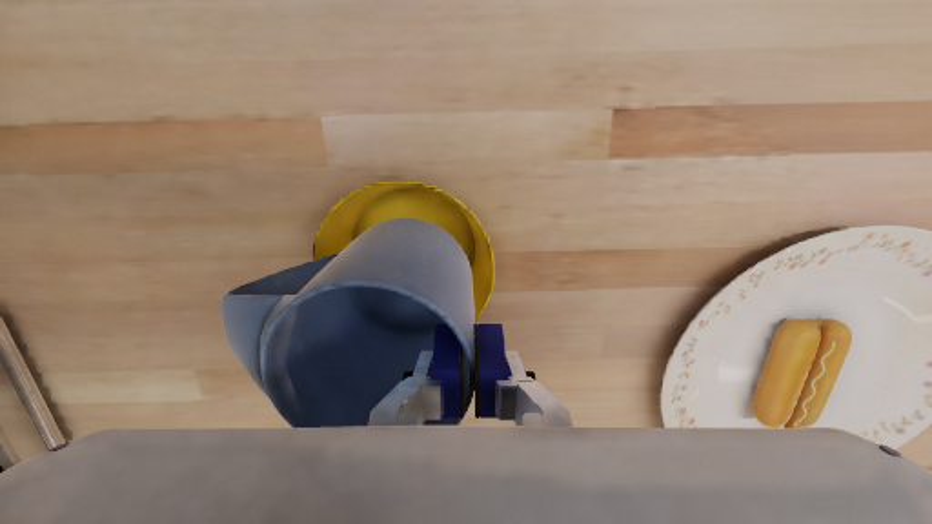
Q1. gripper to the toy hot dog move?? left right up down fwd back
A1. Move the gripper 10.6 inches to the right, 3.4 inches down and 4.1 inches forward.

